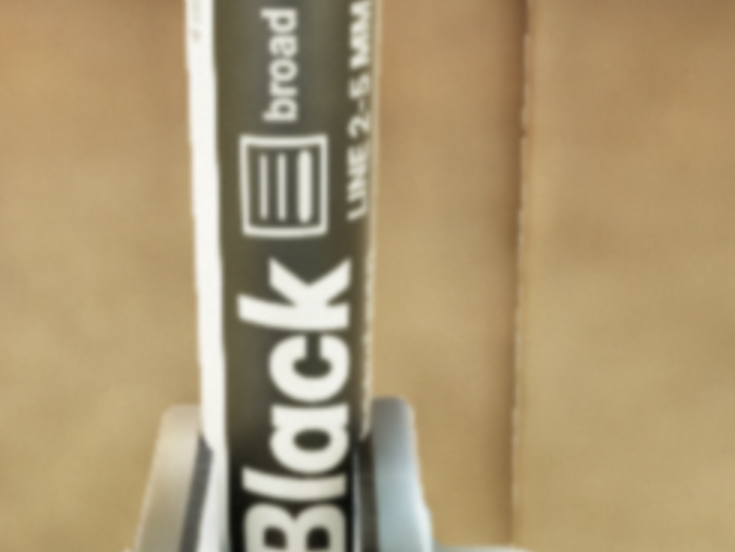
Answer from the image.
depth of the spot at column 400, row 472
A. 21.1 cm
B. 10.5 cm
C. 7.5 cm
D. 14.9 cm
D
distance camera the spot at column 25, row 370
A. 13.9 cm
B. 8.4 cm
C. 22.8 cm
C
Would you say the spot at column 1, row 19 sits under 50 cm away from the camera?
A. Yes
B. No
A
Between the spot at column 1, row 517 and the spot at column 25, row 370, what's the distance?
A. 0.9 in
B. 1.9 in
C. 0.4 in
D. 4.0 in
A
